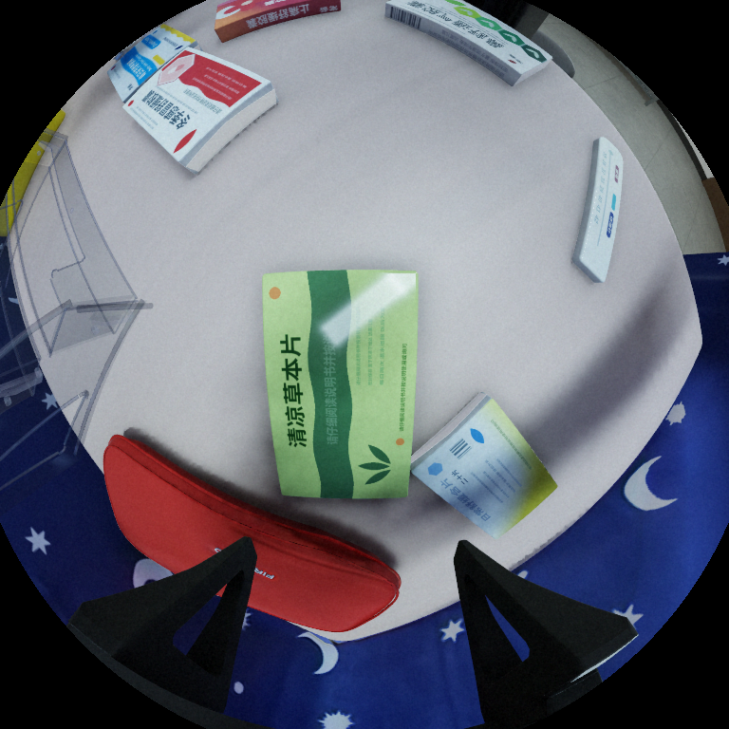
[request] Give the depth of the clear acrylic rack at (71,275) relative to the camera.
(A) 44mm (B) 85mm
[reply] B
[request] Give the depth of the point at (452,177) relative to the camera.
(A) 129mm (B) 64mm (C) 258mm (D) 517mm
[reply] A
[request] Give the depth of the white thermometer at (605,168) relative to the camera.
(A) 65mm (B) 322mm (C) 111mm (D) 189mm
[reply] C
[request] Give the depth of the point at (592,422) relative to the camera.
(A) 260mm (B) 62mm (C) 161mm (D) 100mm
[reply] C
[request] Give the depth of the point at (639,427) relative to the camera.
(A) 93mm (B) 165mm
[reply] B
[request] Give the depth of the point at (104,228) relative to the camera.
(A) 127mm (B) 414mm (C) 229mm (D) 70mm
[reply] A
